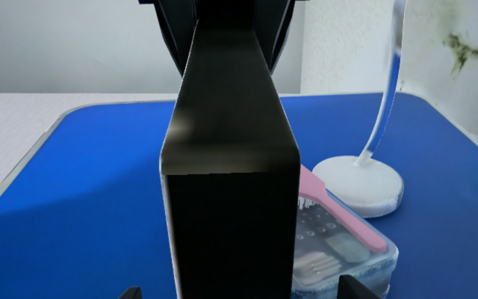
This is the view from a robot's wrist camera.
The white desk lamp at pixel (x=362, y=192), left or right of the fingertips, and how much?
right: 13.4 cm
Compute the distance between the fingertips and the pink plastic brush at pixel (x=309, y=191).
23.0 cm
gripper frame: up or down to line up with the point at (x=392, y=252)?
down
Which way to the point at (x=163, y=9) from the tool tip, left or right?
left
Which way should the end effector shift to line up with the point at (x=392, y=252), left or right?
right
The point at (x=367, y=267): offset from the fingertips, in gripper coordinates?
right: 9.4 cm, down: 10.9 cm, forward: 13.5 cm
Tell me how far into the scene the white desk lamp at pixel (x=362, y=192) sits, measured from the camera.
41.2 cm
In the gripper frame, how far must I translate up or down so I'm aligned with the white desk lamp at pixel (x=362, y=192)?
down: 12.8 cm
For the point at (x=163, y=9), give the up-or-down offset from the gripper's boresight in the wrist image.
up: 6.6 cm
